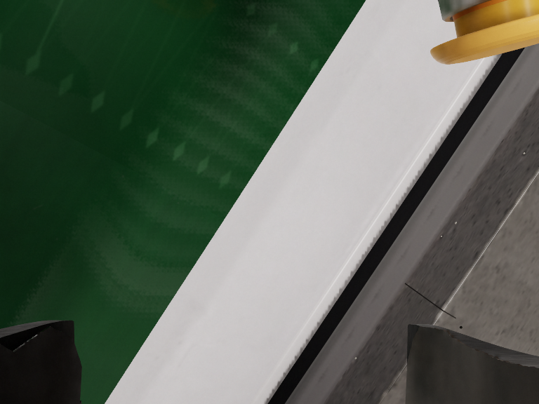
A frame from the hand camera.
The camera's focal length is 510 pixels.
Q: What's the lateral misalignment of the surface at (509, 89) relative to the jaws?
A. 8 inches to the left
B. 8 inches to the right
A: B.
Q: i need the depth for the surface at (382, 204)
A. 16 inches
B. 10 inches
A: A.
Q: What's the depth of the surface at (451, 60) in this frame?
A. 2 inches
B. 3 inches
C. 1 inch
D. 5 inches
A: D.
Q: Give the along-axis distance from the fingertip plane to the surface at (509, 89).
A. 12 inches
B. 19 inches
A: A.
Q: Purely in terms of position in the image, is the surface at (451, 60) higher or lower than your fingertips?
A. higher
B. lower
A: A.
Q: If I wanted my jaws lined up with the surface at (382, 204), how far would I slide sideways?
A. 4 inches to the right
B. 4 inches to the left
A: A.
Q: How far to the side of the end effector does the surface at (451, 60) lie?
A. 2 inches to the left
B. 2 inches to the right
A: B.
